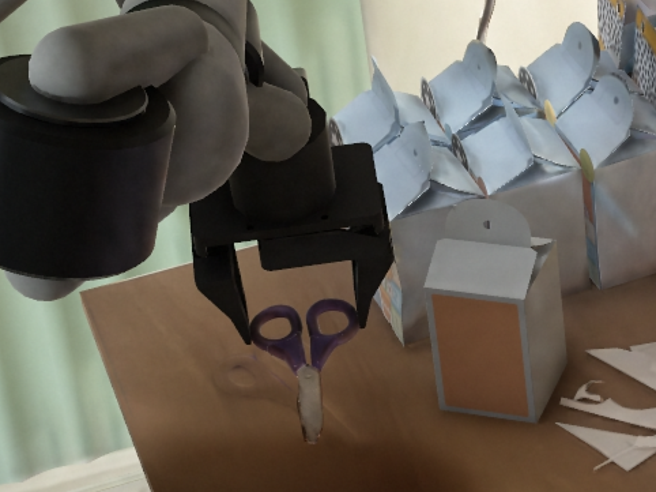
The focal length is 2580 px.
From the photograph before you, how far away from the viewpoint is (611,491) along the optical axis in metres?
1.482

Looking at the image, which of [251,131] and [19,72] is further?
[251,131]

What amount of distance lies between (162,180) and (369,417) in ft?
1.831

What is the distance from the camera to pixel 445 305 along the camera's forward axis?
1.515 meters

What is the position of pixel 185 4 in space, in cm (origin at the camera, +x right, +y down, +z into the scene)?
(-6.3, -10.6, 113.9)

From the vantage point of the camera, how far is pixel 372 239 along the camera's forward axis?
1384 millimetres

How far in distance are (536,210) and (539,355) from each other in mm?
114

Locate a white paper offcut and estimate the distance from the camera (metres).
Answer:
[613, 450], 1.509 metres

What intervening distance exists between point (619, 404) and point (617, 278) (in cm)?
12.3

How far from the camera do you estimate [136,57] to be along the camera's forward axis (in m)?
1.033

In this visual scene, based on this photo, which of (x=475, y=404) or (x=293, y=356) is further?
(x=475, y=404)

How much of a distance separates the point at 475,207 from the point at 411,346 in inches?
5.64

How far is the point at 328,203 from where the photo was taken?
138.4 cm

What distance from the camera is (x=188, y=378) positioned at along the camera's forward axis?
162.4cm

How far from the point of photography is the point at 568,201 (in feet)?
5.275

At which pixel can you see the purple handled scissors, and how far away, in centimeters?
(308, 395), 140.0 centimeters

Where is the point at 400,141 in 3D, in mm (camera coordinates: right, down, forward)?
(45, -65, 1612)

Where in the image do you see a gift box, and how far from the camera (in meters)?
(517, 311), 1.497 meters

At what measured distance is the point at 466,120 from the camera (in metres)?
1.648

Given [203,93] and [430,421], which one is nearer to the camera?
[203,93]
